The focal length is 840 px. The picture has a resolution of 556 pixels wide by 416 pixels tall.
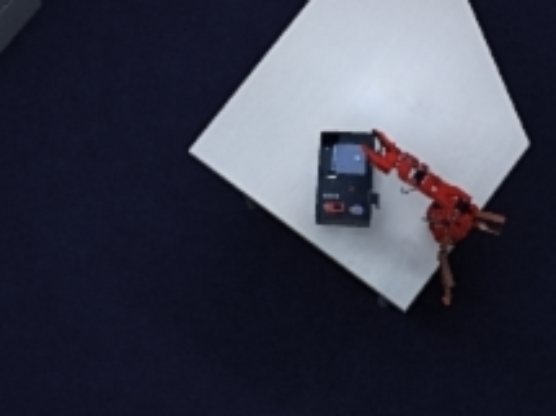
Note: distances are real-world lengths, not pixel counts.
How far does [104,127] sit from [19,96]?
388 millimetres

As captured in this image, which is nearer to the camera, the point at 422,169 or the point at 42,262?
the point at 422,169

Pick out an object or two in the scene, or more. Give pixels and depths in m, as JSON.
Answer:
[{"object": "black task board box", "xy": [350, 164], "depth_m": 2.345}]

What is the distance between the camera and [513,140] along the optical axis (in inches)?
95.16

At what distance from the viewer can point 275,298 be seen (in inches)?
121.39

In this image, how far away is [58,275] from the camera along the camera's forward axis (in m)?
3.157

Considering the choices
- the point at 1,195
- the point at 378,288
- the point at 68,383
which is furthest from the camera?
the point at 1,195

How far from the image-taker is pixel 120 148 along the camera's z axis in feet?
10.719

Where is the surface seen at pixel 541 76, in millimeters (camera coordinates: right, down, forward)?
(1005, -503, 3228)

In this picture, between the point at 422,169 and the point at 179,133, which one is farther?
the point at 179,133

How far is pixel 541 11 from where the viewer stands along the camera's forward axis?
3.293 metres

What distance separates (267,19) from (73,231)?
1.142 meters

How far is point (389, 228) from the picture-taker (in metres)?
2.377

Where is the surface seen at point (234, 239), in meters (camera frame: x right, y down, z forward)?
(-0.167, 0.117, 3.148)

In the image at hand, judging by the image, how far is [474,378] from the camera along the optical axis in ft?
9.743

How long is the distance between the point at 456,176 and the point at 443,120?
175 mm

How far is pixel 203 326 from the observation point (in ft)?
10.086

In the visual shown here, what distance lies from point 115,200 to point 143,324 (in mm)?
497
